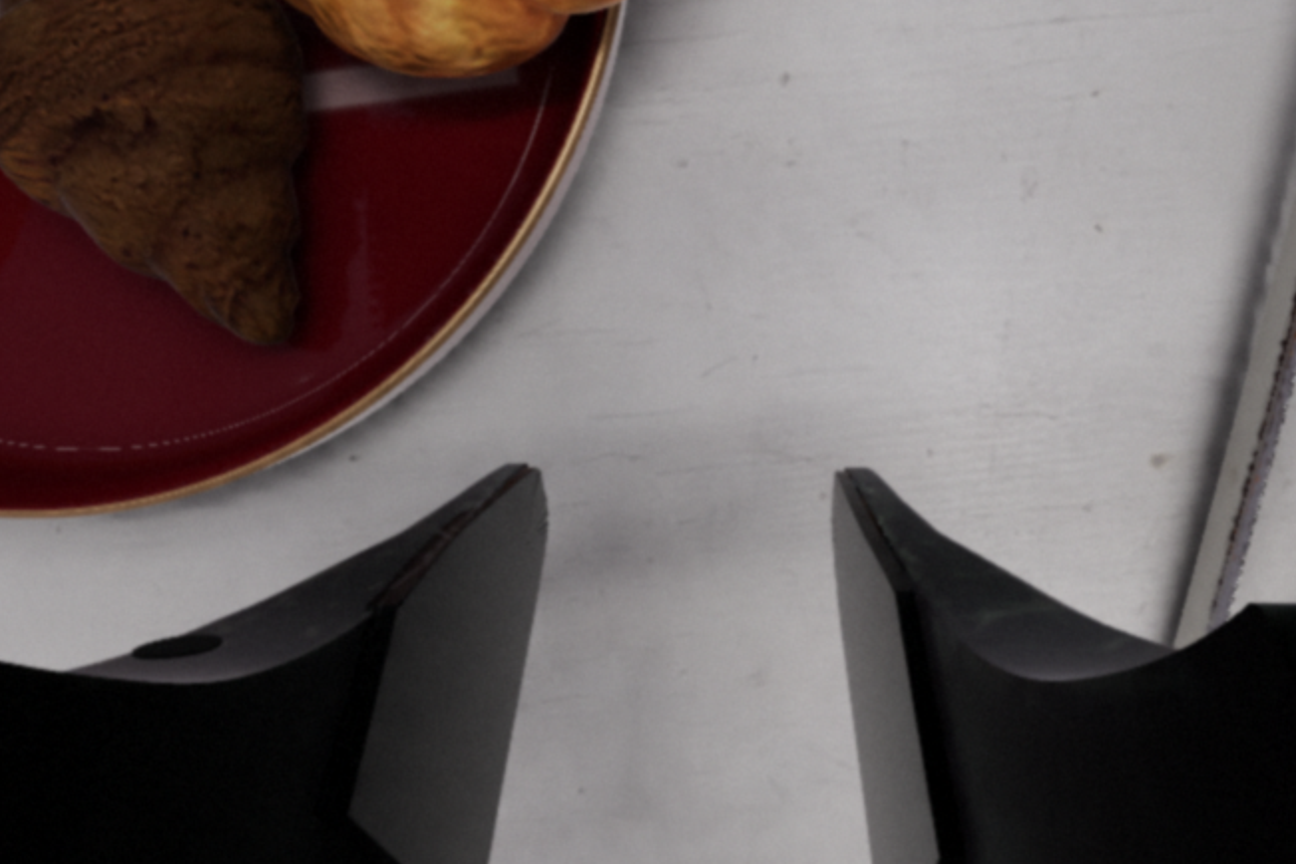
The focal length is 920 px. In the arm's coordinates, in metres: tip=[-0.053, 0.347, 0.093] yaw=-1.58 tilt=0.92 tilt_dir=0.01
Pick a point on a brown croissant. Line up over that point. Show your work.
Brown croissant: pixel (68, 68)
Where the gripper would land: (712, 437)
Gap right in the picture ≈ -0.130 m
Gap up in the picture ≈ 0.079 m
Picture right, in the arm's axes = (cos(yaw), sin(yaw)) = (cos(-1.58), sin(-1.58)) = (-0.009, -1.000)
Picture up, in the arm's axes = (-sin(yaw), cos(yaw)) = (1.000, -0.009)
Move = gap right * picture right + gap up * picture up = -0.130 * (-0.009, -1.000) + 0.079 * (1.000, -0.009) = (0.080, 0.129) m
Goal = tip + move = (-0.053, 0.347) + (0.080, 0.129) = (0.027, 0.476) m
Distance to move = sqrt(0.080^2 + 0.129^2) = 0.152 m
Lined up already (within 0.02 m)? 0.152 >= 0.02, so no
